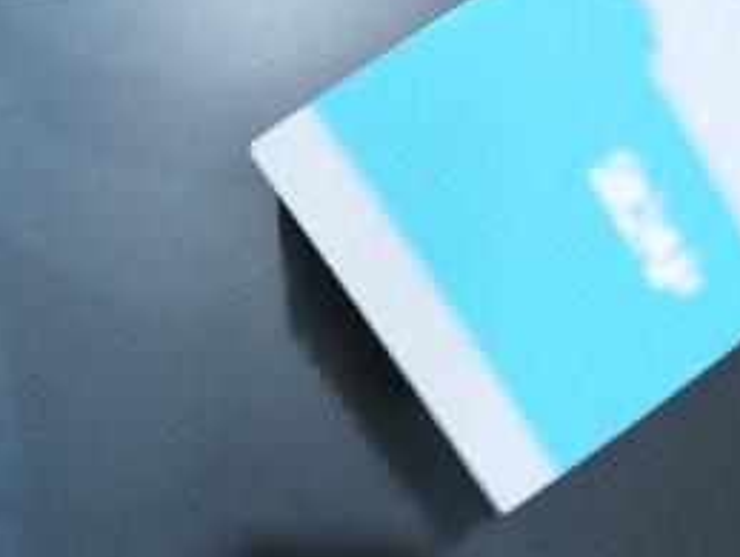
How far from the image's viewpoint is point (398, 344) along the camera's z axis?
0.063 metres

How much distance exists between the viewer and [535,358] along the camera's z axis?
64mm

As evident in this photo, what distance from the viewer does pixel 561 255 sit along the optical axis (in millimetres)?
64

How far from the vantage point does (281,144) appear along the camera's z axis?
6.2 centimetres

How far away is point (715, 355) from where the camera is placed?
0.065m

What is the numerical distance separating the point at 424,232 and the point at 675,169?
2.2cm

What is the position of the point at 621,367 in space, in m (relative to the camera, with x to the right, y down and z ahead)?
(0.021, 0.007, 0.065)

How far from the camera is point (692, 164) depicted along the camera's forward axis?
0.064 metres

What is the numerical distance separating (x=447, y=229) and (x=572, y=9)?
0.021 m

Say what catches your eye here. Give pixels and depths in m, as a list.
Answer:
- white box [521,207]: 0.063 m

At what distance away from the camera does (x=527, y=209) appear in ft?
0.208

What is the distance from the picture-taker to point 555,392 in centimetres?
6.4

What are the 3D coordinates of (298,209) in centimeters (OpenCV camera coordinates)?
(-0.5, -0.5, 6.2)
